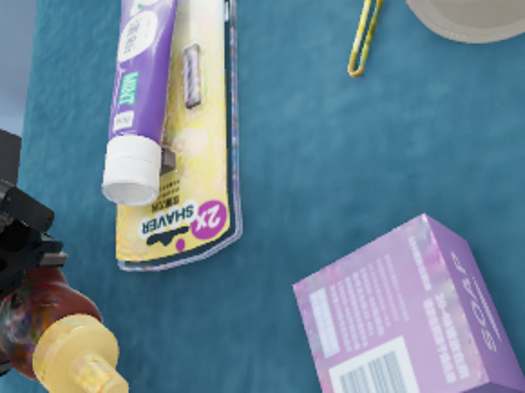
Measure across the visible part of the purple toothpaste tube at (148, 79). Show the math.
Actual size ≈ 3.4 cm
Edge pixels: (115, 76), (168, 81)
Apparent size = √((168 − 115)² + (81 − 76)²) = 53 px
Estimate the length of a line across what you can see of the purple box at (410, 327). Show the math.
Actual size ≈ 7.5 cm
Edge pixels: (315, 361), (492, 299)
Apparent size = √((492 − 315)² + (361 − 299)²) = 188 px
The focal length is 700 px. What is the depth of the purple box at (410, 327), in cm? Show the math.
Depth = focal length × actual size ÷ apparent size = 700 × 7.5 ÷ 188 = 27.9 cm
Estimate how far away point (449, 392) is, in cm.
25.0
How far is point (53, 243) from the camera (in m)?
0.373
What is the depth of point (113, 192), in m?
0.414
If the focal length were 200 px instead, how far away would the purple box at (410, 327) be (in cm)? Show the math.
Depth = focal length × actual size ÷ apparent size = 200 × 7.5 ÷ 188 = 8.0 cm
